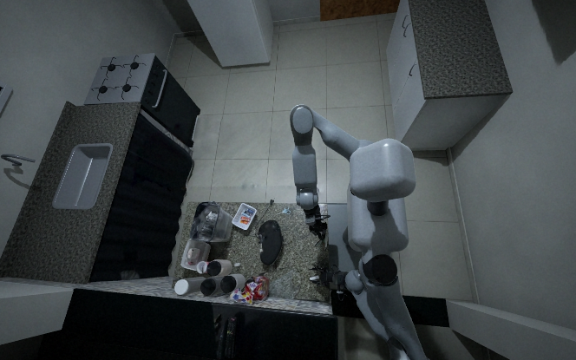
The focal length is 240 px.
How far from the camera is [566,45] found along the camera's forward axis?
1166mm

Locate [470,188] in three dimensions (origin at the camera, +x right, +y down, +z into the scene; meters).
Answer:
(1.440, 0.068, 1.929)

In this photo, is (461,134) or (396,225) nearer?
(396,225)

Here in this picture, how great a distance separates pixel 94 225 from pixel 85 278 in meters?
0.328

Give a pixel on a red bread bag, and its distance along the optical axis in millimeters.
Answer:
(258, 292), 1285 millimeters

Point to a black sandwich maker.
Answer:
(271, 234)

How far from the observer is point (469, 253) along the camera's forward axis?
6.359ft

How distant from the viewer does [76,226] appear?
1.611 meters

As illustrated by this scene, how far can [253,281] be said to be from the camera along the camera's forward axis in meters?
1.308

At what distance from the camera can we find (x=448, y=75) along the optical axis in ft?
5.217

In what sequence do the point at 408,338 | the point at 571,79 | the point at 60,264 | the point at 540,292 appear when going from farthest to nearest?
the point at 60,264
the point at 540,292
the point at 571,79
the point at 408,338

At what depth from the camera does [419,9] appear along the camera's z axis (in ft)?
5.920

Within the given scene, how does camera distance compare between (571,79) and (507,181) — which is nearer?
(571,79)

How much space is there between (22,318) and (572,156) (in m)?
2.649

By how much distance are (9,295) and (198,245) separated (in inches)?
33.92

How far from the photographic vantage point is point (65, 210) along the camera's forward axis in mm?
1669

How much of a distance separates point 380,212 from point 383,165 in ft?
1.009

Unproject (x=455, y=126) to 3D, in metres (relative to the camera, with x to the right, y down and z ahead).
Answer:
(1.296, -0.417, 1.881)

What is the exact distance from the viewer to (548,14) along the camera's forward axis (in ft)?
4.110
